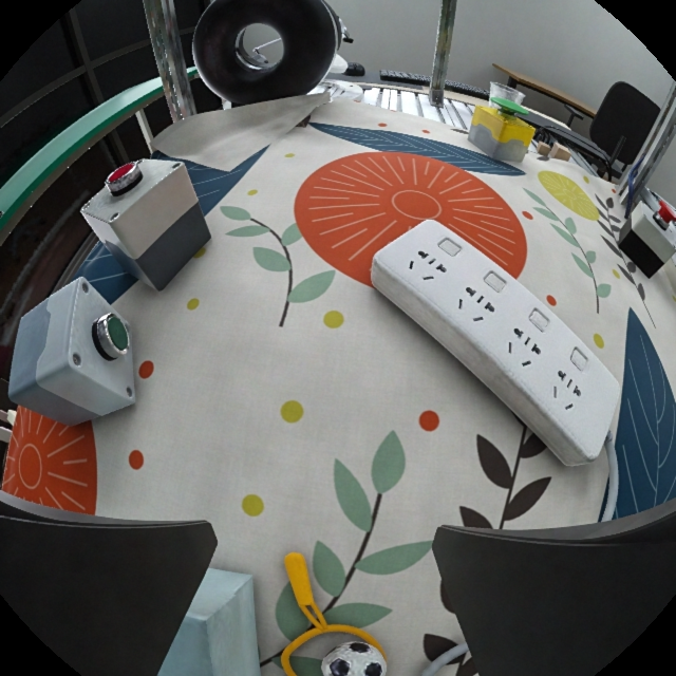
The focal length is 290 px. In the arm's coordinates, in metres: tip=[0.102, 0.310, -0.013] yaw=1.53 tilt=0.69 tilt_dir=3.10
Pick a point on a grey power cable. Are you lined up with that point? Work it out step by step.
Grey power cable: at (613, 456)
Going straight down, the gripper lands at: (329, 516)
Error right in the image ≈ 0.200 m
Error up in the image ≈ 0.008 m
Image right, in the arm's axes = (cos(yaw), sin(yaw)) = (cos(1.53), sin(1.53)) = (0.041, 0.999)
Image up, in the arm's axes = (-sin(yaw), cos(yaw)) = (-0.999, 0.041)
Move = error right * image right + error up * image up = 0.200 * (0.041, 0.999) + 0.008 * (-0.999, 0.041) = (0.000, 0.200) m
Goal = tip + move = (0.102, 0.310) + (0.000, 0.200) = (0.102, 0.510) m
Distance to move = sqrt(0.000^2 + 0.200^2) = 0.200 m
Lined up (within 0.02 m)? 0.200 >= 0.02, so no
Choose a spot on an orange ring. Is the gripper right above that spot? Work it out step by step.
Orange ring: at (295, 570)
Going straight down, the gripper lands at: (329, 516)
Error right in the image ≈ -0.018 m
Error up in the image ≈ -0.034 m
Image right, in the arm's axes = (cos(yaw), sin(yaw)) = (cos(1.53), sin(1.53)) = (0.041, 0.999)
Image up, in the arm's axes = (-sin(yaw), cos(yaw)) = (-0.999, 0.041)
Move = error right * image right + error up * image up = -0.018 * (0.041, 0.999) + (-0.034) * (-0.999, 0.041) = (0.033, -0.019) m
Goal = tip + move = (0.102, 0.310) + (0.033, -0.019) = (0.135, 0.291) m
Distance to move = sqrt(0.033^2 + (-0.019)^2) = 0.038 m
Lined up (within 0.02 m)? 0.038 >= 0.02, so no
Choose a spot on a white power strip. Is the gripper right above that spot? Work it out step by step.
White power strip: at (555, 385)
Going straight down, the gripper lands at: (329, 516)
Error right in the image ≈ 0.140 m
Error up in the image ≈ 0.064 m
Image right, in the arm's axes = (cos(yaw), sin(yaw)) = (cos(1.53), sin(1.53)) = (0.041, 0.999)
Image up, in the arm's axes = (-sin(yaw), cos(yaw)) = (-0.999, 0.041)
Move = error right * image right + error up * image up = 0.140 * (0.041, 0.999) + 0.064 * (-0.999, 0.041) = (-0.058, 0.142) m
Goal = tip + move = (0.102, 0.310) + (-0.058, 0.142) = (0.044, 0.452) m
Distance to move = sqrt((-0.058)^2 + 0.142^2) = 0.153 m
Lined up (within 0.02 m)? 0.153 >= 0.02, so no
